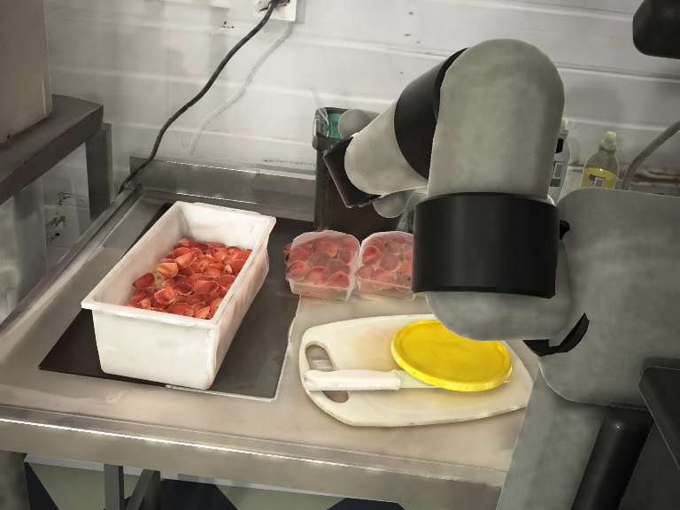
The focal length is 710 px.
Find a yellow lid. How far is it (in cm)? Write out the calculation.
Position in the image: (431, 349)
Edge pixels: (393, 337), (508, 377)
Size in the image = √((508 − 393)² + (377 − 337)²) = 122 px
Physical size ≈ 16.3 cm
Depth = focal length × physical size ÷ size in the image = 710 × 16.3 ÷ 122 = 94.9 cm
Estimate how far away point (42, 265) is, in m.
1.34
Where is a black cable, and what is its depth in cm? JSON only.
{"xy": [271, 7], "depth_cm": 121.9}
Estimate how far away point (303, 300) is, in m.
1.09
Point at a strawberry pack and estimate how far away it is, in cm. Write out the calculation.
Position in the image: (320, 251)
Edge pixels: (285, 261), (357, 267)
Size in the image = √((357 − 285)² + (267 − 261)²) = 72 px
Physical size ≈ 11.4 cm
Depth = focal length × physical size ÷ size in the image = 710 × 11.4 ÷ 72 = 112.4 cm
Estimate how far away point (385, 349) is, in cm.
98.8
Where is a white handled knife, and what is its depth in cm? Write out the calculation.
Position in the image: (371, 378)
Edge pixels: (302, 380), (419, 379)
Size in the image = √((419 − 302)² + (380 − 379)²) = 117 px
Physical size ≈ 15.4 cm
Depth = focal length × physical size ÷ size in the image = 710 × 15.4 ÷ 117 = 93.5 cm
